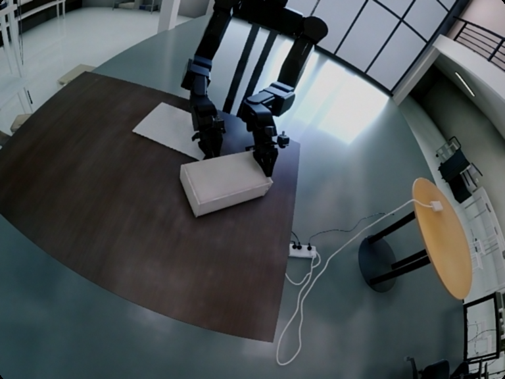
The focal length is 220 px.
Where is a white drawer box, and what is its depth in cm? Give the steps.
Location: (246, 175)
Endpoints: (218, 156), (234, 204)
Apparent span = √((234 - 218)² + (204 - 156)²) = 51 px
Real span ≈ 15.4 cm
Depth = focal length · real span / apparent span = 220 · 15.4 / 51 = 66.4 cm
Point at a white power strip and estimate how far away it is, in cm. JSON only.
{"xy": [303, 250], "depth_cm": 148.7}
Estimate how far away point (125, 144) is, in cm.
64.9
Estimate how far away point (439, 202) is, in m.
1.21
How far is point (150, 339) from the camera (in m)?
0.90
